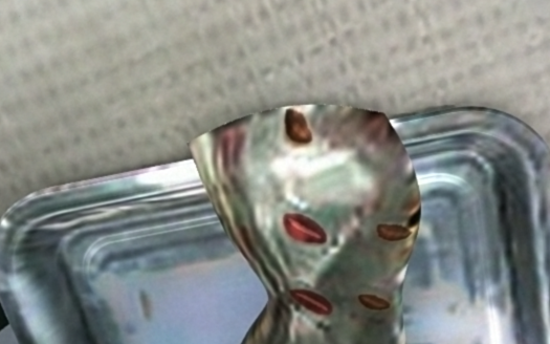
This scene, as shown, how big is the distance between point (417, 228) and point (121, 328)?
0.167 metres

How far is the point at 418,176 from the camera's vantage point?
0.194 metres

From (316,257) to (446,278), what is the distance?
81 millimetres

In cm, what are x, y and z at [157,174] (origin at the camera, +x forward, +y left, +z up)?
(19.6, 5.0, -0.1)

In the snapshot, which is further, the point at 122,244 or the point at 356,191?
the point at 122,244

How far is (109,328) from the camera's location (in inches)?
9.45

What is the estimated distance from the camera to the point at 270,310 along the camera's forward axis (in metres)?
0.191

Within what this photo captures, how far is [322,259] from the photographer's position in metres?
0.170

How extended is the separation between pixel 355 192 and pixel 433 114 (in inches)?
1.96

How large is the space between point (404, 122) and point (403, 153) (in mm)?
21

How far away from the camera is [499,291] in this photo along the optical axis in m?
0.202

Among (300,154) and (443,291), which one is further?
(443,291)

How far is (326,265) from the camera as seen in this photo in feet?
0.559

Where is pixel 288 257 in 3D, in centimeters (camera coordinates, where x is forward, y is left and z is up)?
(17.1, -0.7, -3.5)

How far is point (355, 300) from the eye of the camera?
0.583 feet

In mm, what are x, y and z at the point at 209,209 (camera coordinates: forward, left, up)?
(215, 31, -19)

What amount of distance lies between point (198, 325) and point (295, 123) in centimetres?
13.1

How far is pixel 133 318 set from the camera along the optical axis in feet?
0.775

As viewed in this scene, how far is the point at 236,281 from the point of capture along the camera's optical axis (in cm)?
22.2

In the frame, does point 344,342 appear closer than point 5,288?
Yes

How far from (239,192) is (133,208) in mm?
76

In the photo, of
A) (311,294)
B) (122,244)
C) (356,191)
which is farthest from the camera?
(122,244)

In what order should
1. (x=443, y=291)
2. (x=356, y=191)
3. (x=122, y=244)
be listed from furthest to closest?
(x=122, y=244)
(x=443, y=291)
(x=356, y=191)
